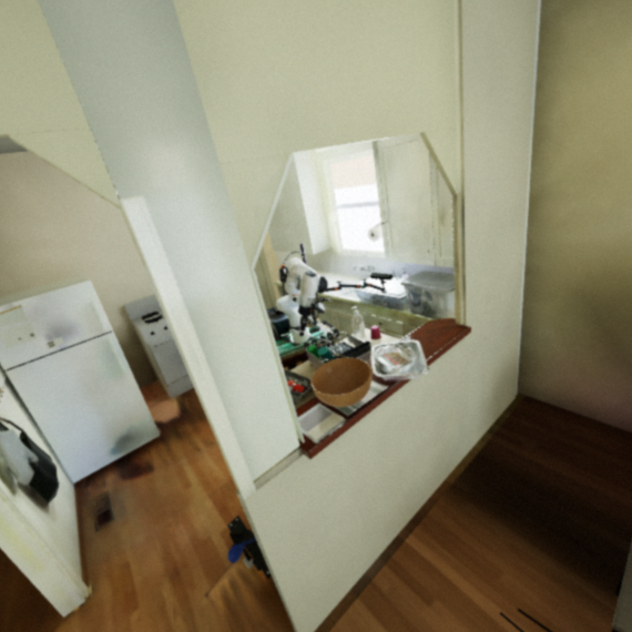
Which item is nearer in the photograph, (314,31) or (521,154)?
(314,31)

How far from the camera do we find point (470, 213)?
175.3cm

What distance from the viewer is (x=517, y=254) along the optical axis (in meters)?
2.228

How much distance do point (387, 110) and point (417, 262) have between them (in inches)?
60.31

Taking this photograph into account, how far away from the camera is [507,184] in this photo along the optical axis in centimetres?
194.1

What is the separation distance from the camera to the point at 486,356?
2.249 metres

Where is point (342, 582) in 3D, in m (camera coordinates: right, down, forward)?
(0.135, 1.382, 1.705)

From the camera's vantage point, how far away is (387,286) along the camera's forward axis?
111.49 inches

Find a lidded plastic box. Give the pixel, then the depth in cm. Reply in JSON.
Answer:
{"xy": [429, 282], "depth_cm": 241.5}

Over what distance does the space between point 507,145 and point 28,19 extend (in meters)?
2.086

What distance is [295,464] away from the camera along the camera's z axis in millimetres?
1320

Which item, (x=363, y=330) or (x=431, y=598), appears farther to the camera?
(x=363, y=330)

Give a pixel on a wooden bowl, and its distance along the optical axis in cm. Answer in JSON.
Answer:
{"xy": [346, 385], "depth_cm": 158.9}

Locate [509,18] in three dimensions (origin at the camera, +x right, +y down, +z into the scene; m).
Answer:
(0.965, -1.485, 1.609)

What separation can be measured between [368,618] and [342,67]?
2.419m

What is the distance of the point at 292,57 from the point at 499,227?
158.3cm

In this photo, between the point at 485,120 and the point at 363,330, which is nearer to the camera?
the point at 485,120

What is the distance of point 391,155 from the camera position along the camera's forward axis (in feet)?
8.050

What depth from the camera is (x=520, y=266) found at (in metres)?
2.304

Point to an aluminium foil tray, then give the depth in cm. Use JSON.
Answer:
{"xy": [419, 362], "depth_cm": 163.5}
